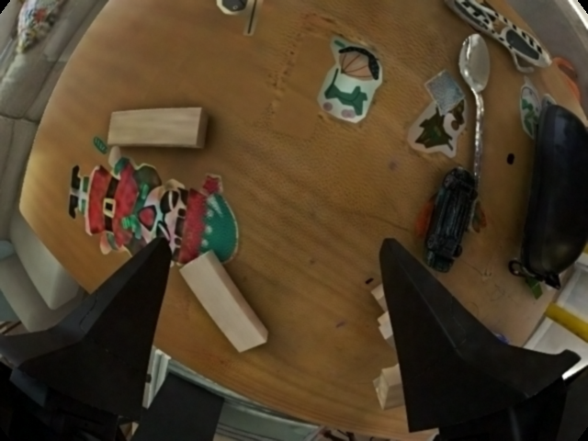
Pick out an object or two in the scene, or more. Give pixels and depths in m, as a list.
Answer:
- black glasses case (555,206): 0.117 m
- spoon (479,77): 0.139 m
- wooden block (125,123): 0.135 m
- black toy car (442,247): 0.143 m
- white sunglasses (470,9): 0.116 m

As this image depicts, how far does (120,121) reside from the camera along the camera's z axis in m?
0.134

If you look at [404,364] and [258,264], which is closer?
[404,364]

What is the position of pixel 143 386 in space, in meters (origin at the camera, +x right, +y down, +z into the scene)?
(-0.057, 0.063, 0.067)

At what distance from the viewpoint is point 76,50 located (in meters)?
0.132

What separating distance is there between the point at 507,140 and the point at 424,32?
0.376ft

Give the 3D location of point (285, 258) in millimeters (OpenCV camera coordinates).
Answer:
(-6, 26, 166)

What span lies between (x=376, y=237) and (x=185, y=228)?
0.133 meters

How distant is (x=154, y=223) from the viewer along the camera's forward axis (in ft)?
0.529

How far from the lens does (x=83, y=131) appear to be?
148mm

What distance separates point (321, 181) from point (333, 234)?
0.036 m

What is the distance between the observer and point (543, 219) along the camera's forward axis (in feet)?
0.416

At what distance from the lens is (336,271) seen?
6.59 inches

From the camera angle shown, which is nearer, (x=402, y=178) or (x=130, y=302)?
(x=130, y=302)

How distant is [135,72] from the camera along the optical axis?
0.141 meters

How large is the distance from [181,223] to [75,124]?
0.144 meters

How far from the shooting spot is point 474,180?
0.142 m

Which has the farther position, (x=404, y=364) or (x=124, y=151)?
(x=124, y=151)
